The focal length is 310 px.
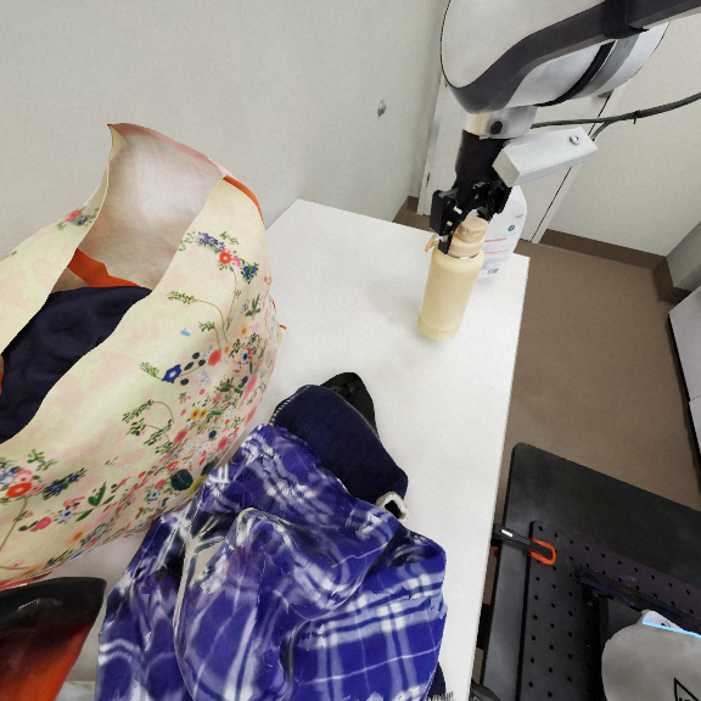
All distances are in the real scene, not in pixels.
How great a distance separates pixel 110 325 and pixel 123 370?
5.72 inches

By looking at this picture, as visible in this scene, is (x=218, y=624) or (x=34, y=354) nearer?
(x=218, y=624)

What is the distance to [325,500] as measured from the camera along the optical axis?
15.73 inches

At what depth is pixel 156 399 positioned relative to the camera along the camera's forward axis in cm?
32.8

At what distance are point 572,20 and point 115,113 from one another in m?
0.63

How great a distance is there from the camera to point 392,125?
1677 mm

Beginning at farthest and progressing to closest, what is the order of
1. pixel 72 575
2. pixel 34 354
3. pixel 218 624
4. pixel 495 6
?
1. pixel 72 575
2. pixel 34 354
3. pixel 218 624
4. pixel 495 6

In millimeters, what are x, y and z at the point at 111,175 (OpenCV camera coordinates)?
(-322, -238, 437)

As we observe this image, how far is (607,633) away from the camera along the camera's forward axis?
1.387 ft

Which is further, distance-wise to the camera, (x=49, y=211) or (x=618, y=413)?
(x=618, y=413)

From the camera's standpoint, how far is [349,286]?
80.9 centimetres

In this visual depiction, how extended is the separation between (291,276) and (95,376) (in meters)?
0.59

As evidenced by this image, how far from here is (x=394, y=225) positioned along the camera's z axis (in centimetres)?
96.5

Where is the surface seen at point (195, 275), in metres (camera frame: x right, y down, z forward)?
(-0.175, -0.086, 0.363)

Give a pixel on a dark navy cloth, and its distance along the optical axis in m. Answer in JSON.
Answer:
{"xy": [318, 413], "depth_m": 0.484}

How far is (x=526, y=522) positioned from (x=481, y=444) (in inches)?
6.10

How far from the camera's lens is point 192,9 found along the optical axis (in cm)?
55.9

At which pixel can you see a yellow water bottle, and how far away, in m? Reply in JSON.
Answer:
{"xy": [441, 309], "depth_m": 0.594}

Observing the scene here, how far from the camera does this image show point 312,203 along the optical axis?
1.03 metres
